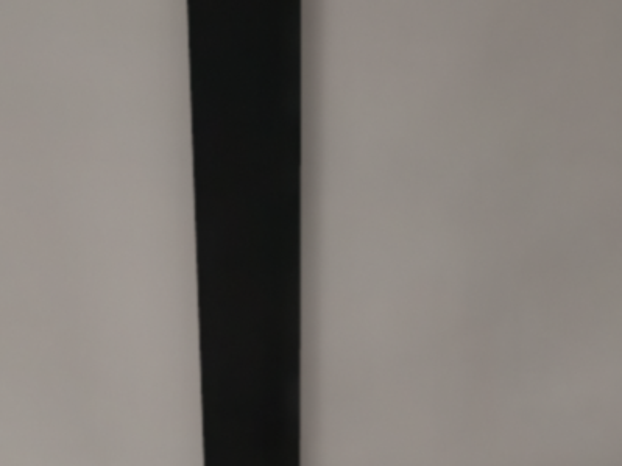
Question: The spot at (256,208) is how far from the thin black strip at (240,27) in cm?
Answer: About 1.4 centimetres

Question: Find the distance between the spot at (256,58) and the camera. Report lengths in cm.
Answer: About 10.6 centimetres

Question: If I'm looking through this camera, how far away is the spot at (217,377) in cm?
Answer: About 11.9 centimetres

Question: What is the direct line distance between the spot at (273,117) and the spot at (256,58) in cm?
Answer: About 0.5 centimetres

Question: what's the real distance the spot at (225,159) to the spot at (295,169)
Report lengths in cm.
Answer: About 0.5 centimetres

Question: Give me the depth of the thin black strip at (240,27). Report lengths in cm.
Answer: About 10.5 centimetres

Question: Report the depth value at the spot at (256,208). Report lengths in cm.
Answer: About 11.2 centimetres

Question: Estimate how far the spot at (217,377) lies from the spot at (229,197) in the physical scene. Report lengths in cm.
Answer: About 1.6 centimetres

